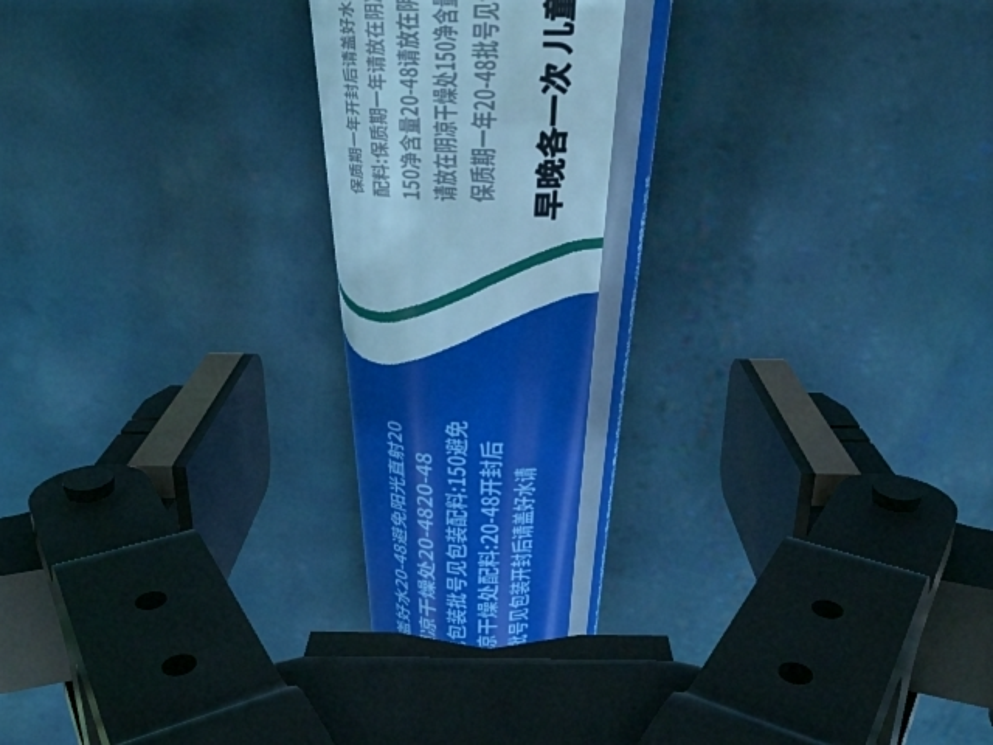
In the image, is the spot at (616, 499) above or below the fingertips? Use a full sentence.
In the image, the spot at (616, 499) is below the fingertips.

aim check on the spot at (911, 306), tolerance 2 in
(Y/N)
N

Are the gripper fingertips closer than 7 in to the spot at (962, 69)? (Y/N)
Y

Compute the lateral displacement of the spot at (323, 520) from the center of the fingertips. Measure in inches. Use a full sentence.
For the fingers to line up with the spot at (323, 520), the hand should shift 1.3 in left.

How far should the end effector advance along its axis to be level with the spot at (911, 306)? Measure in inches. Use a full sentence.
Projected onto the approach axis, the distance from the fingertips to the spot at (911, 306) comes to 1.1 in.

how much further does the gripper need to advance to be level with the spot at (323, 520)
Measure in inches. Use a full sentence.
Depth-wise, along the approach, the spot at (323, 520) lies in front of the fingers by 1.0 in.

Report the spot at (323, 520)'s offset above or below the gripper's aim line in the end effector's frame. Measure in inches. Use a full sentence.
The gripper's vertical error to the spot at (323, 520), expressed in its own frame, is 1.3 in down.

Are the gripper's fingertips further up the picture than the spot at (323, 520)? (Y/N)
Y.

